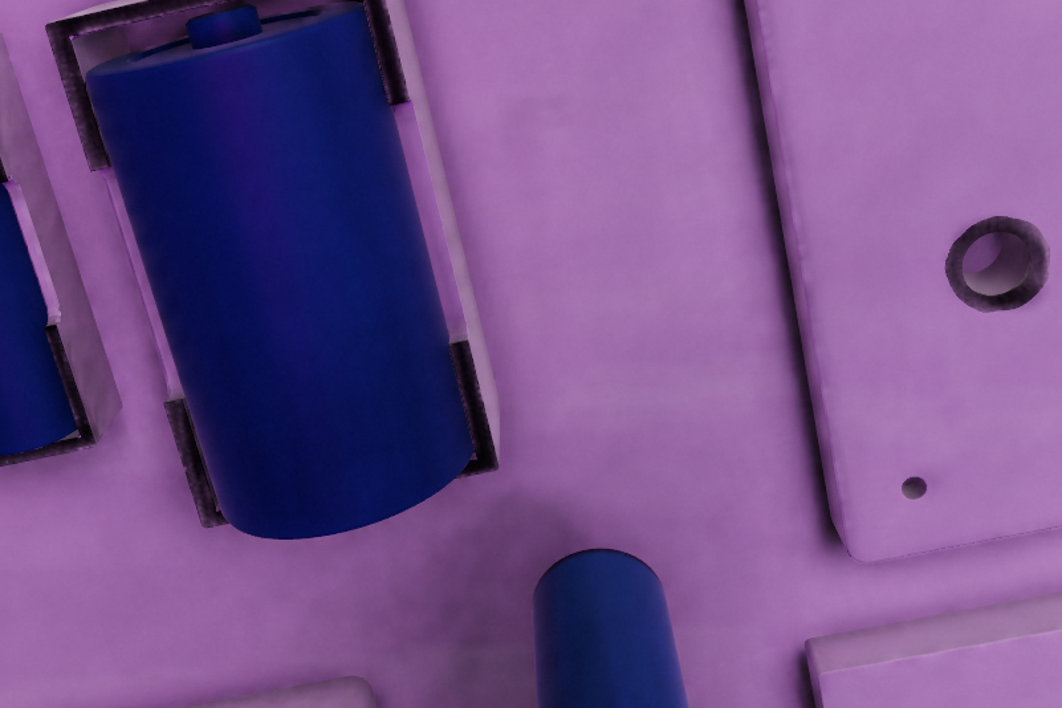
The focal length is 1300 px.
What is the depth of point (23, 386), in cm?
16.9
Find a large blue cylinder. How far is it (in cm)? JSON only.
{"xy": [302, 138], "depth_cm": 14.1}
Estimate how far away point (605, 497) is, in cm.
18.7
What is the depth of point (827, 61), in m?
0.161
